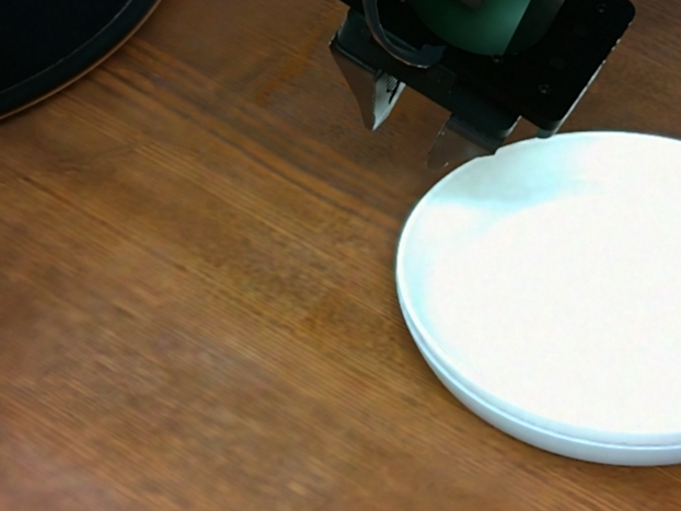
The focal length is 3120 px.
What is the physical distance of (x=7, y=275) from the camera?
1284mm

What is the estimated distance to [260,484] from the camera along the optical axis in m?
1.20

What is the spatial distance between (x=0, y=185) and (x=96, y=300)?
3.22 inches

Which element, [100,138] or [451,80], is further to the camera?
[100,138]

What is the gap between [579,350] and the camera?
4.089 feet

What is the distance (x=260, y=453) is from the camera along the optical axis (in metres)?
1.22

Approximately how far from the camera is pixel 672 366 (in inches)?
48.87

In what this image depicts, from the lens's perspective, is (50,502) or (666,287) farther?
(666,287)

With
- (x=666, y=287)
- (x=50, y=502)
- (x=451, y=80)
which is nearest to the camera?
(x=451, y=80)

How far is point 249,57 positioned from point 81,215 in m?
0.13

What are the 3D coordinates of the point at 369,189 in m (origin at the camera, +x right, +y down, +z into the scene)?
(0.012, -0.028, 1.331)

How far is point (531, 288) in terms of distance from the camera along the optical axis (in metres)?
1.27

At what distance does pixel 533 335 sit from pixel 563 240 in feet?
0.20

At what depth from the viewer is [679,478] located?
1215 millimetres

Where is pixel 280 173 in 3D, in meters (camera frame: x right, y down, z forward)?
(-0.026, -0.035, 1.336)

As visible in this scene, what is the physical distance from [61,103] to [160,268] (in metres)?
0.11

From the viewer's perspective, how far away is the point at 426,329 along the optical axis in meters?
1.25

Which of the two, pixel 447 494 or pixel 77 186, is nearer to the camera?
pixel 447 494

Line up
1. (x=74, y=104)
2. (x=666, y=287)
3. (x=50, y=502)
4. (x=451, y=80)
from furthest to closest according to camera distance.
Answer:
(x=74, y=104) > (x=666, y=287) > (x=50, y=502) > (x=451, y=80)

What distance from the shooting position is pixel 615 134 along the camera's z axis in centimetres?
132.3

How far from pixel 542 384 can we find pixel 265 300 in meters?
0.12

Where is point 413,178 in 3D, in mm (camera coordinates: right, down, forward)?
(31, -33, 1337)

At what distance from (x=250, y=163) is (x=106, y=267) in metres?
0.09
